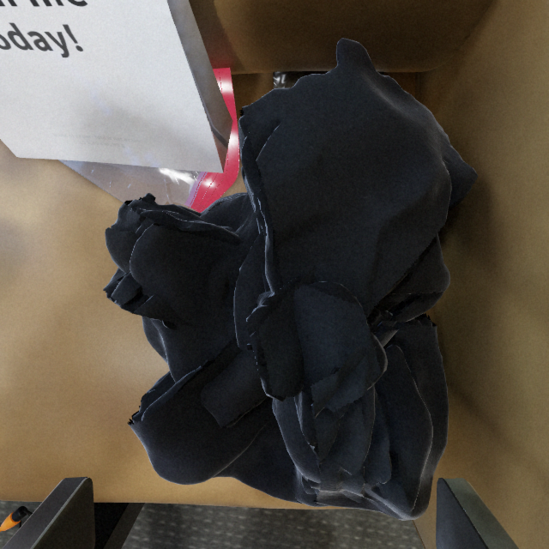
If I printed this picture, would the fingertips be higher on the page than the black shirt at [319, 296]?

no

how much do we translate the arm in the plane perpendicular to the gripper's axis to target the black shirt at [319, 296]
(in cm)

2.6 right, then 3.8 up

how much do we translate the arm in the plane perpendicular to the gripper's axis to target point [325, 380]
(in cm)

2.7 right, then 0.2 up

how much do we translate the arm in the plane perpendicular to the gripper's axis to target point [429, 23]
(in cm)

12.5 right, then 23.7 up

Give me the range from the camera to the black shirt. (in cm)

20.2

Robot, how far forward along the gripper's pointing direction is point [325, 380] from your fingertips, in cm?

7.2

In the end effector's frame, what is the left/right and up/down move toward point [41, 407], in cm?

24.7 left, then 11.3 down

